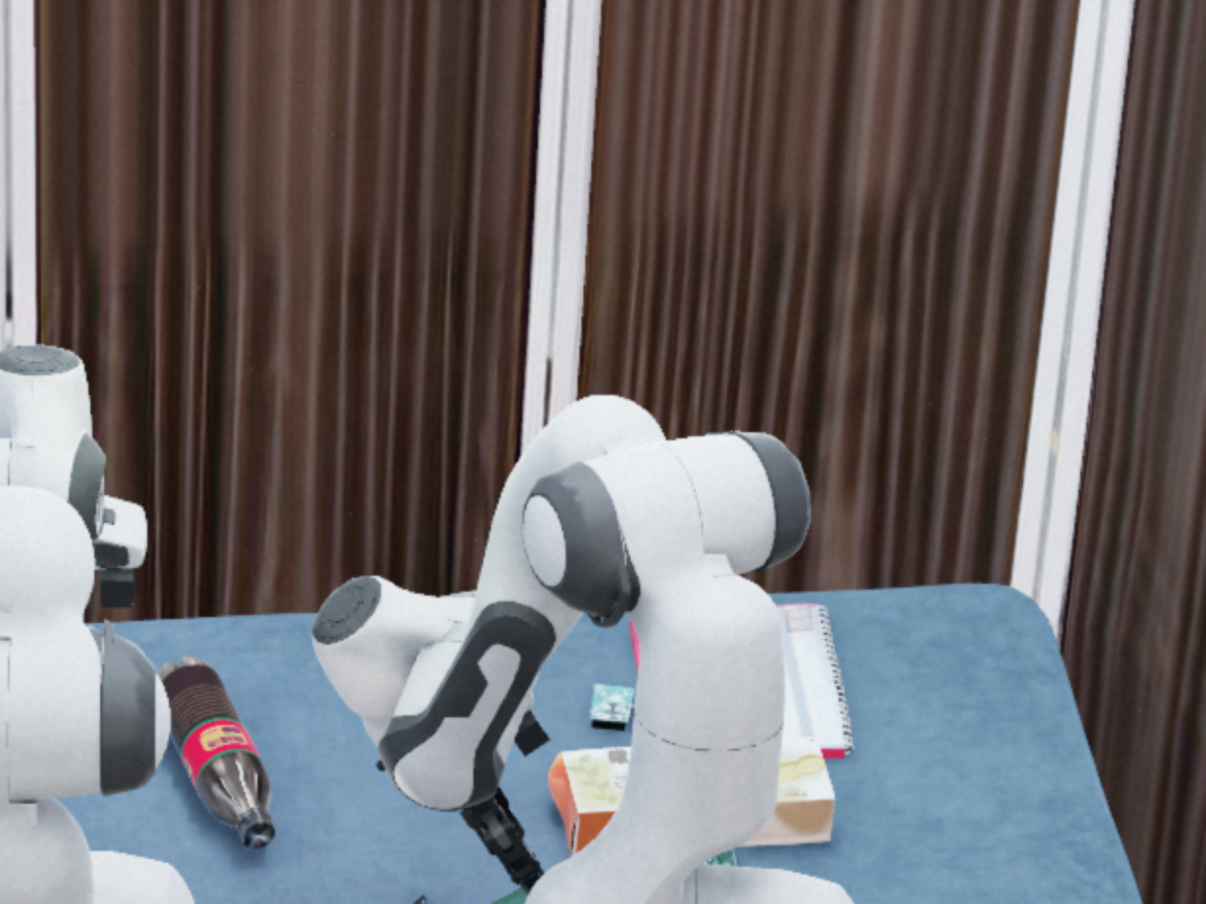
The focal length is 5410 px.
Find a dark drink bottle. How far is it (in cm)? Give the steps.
Location: (193, 696)
Opposite edges: (181, 758), (245, 726)
Size in the image = sqrt((245 - 181)^2 + (758 - 726)^2) = 72 px
True size ≈ 6.3 cm
Distance = focal length * true size / size in the image = 5410 * 6.3 / 72 = 473.4 cm
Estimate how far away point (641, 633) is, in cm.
394.1
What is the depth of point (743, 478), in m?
3.951
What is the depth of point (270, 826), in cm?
466.4
